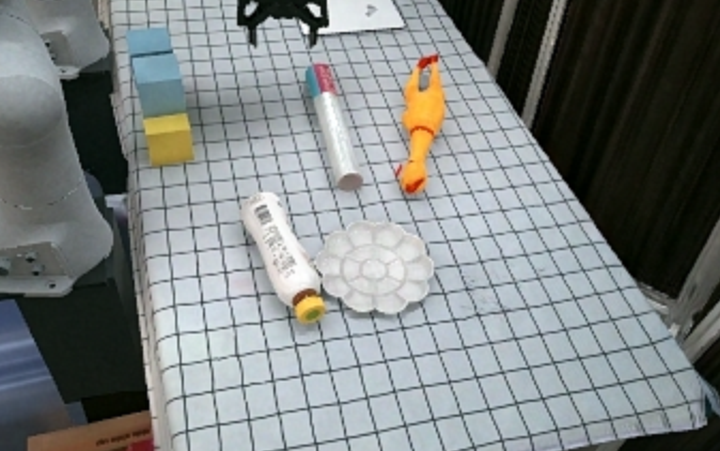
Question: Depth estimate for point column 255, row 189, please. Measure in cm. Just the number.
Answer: 116.3

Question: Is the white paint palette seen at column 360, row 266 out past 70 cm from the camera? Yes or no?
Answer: yes

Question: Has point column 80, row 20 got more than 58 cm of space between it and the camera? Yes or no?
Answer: yes

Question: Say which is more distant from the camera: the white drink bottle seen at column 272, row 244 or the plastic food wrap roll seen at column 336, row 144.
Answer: plastic food wrap roll

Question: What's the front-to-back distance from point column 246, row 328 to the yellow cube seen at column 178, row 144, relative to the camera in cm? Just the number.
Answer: 17.3

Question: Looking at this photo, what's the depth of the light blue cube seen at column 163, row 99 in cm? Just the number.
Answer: 113.6

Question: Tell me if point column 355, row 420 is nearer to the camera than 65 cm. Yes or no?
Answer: no

